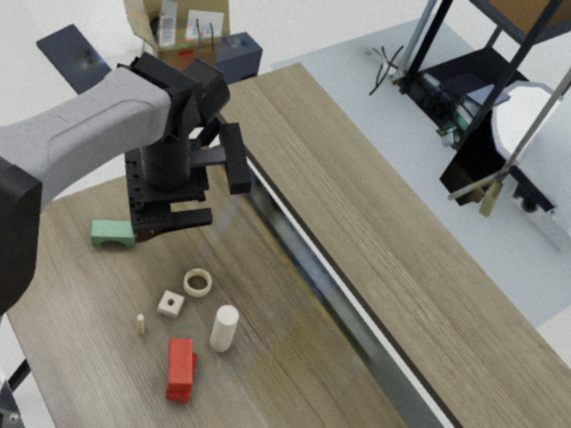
The small square block @ (171,297) has a depth from the camera of 83.9 cm.
The estimated depth of the red arch @ (177,356) from the camera is 74.6 cm.
When the spot at (172,124) and the green arch @ (104,231) are compared by distance to the camera, the closer is the spot at (172,124).
The depth of the wooden ring @ (200,293) is 85.5 cm.
In camera coordinates, the spot at (166,164) has a depth of 66.8 cm.
The green arch @ (104,231) and the wooden ring @ (200,293) sit about 17.0 cm from each other.
